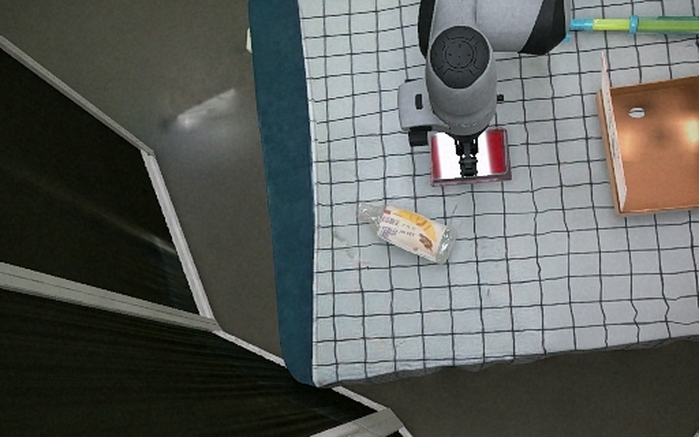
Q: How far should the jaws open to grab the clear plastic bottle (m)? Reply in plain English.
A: Somewhere near 0.06 meters.
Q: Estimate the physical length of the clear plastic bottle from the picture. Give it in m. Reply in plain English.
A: About 0.17 meters.
